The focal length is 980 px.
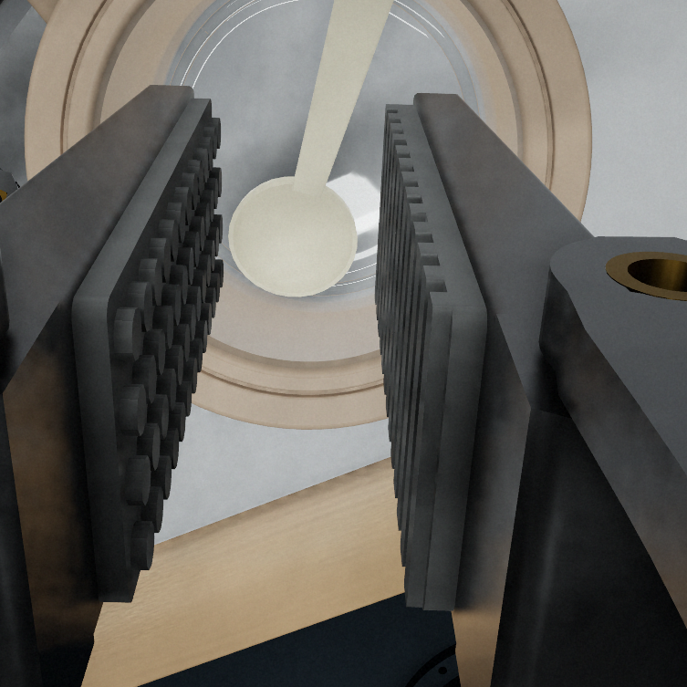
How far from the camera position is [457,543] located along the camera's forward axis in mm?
61

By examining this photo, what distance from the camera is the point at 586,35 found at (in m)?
0.22

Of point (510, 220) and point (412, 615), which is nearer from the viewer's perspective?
point (510, 220)

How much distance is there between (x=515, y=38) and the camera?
13.3 cm

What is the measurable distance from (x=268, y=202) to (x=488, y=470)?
17.0 centimetres

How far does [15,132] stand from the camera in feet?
0.74

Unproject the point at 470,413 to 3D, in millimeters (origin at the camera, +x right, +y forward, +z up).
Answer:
(7, 57, -4)

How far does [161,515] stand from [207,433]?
18.0cm

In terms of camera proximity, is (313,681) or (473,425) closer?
(473,425)

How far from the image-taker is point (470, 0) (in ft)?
0.43

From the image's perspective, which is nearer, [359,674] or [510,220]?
[510,220]

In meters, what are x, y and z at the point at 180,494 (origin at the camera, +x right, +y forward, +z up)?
(-0.042, 0.250, -0.039)

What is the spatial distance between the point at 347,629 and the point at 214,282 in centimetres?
66.0

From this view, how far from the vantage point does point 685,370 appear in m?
0.04

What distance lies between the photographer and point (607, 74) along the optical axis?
0.23 meters

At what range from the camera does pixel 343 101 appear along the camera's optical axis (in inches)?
7.31

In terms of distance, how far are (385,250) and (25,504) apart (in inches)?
2.19

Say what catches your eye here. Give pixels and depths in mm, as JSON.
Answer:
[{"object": "beige spoon", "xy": [271, 232], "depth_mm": 223}]
